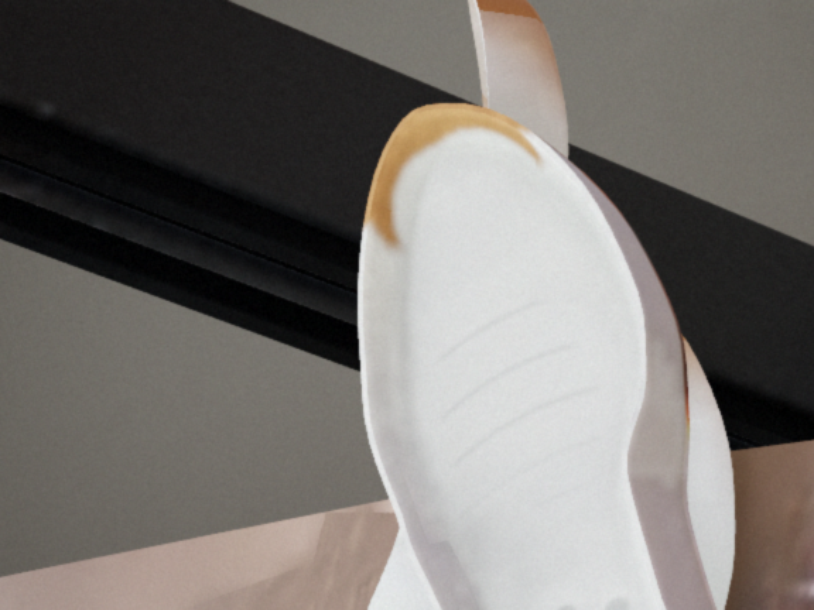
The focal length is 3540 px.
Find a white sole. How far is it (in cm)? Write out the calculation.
Location: (591, 363)
Endpoints: (361, 382), (683, 343)
Apparent size = √((683 − 361)² + (382 − 343)²) = 324 px
Actual size ≈ 9.9 cm
Distance from the camera = focal length × actual size ÷ apparent size = 3540 × 9.9 ÷ 324 = 108.2 cm
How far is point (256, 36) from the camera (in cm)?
166.8
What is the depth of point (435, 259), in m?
1.058
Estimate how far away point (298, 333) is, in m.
1.715
